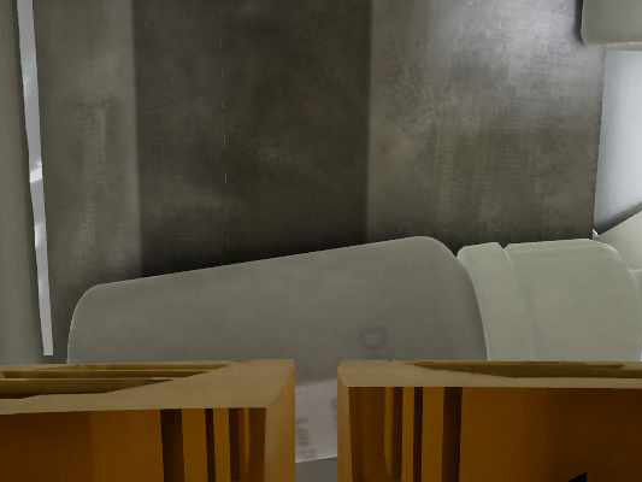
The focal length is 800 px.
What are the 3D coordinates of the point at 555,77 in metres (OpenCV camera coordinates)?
(0.029, -0.020, 0.098)

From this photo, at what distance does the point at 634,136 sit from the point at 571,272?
0.111 ft

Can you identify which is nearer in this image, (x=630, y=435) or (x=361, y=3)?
(x=630, y=435)

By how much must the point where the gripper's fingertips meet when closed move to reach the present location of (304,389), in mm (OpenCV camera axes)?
(-1, -1, 3)

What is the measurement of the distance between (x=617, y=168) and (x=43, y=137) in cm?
7.6

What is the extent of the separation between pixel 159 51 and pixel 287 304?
37mm

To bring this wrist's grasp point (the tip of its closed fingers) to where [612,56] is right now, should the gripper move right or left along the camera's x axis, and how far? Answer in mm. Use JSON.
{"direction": "right", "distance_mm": 39}

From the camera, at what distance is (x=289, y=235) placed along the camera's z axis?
0.330 feet

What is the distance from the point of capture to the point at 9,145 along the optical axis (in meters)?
0.10

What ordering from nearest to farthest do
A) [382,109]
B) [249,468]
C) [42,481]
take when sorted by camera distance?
1. [42,481]
2. [249,468]
3. [382,109]

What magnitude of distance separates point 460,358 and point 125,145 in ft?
0.16

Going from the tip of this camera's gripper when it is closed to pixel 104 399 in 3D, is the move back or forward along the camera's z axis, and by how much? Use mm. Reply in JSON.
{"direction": "back", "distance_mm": 58}

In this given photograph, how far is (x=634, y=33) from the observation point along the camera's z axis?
86mm

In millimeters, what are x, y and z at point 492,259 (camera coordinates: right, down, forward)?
(18, 2, 86)

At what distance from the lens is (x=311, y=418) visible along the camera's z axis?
0.267 feet

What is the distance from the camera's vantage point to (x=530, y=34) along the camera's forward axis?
97mm

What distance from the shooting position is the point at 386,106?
0.319 ft

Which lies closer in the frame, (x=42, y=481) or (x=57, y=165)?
(x=42, y=481)

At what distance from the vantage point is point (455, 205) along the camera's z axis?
3.97 inches

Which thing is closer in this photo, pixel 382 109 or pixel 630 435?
pixel 630 435

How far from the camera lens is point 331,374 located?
8.0 centimetres

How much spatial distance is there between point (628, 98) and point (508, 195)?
2.3 centimetres

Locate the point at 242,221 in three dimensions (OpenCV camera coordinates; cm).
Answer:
(-1.0, -0.2, 10.0)

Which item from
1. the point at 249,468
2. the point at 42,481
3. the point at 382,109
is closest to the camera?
the point at 42,481

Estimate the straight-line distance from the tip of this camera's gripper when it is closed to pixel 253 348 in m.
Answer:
0.009

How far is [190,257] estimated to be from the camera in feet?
0.33
